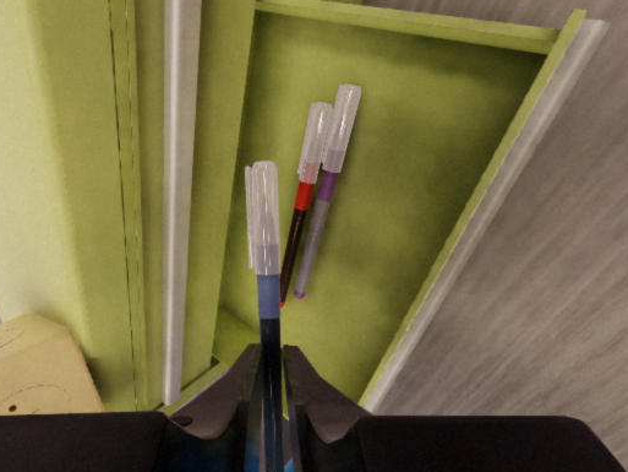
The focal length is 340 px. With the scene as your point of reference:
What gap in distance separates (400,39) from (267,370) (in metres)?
0.16

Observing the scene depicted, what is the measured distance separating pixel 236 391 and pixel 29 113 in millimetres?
103

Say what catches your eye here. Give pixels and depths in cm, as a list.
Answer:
- pale purple pen (317, 226): 21.6 cm
- dark brown pen (305, 186): 21.2 cm

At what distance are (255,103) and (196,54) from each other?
0.10m

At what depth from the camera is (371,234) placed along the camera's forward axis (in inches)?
8.27

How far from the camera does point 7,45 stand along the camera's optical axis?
0.09 meters

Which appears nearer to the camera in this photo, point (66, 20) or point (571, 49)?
point (66, 20)

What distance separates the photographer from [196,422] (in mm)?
61

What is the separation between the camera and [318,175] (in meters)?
0.22

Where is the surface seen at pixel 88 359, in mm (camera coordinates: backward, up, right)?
(-141, -59, -108)

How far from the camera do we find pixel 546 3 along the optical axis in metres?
0.18

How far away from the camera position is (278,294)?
0.443ft

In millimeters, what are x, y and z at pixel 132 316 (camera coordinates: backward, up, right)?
(-154, -41, -92)

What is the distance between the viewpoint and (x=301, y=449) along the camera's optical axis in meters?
0.07

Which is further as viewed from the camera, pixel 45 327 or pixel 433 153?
pixel 433 153

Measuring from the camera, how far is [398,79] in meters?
0.18

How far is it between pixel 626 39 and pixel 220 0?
0.546ft

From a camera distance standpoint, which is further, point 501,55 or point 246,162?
point 246,162
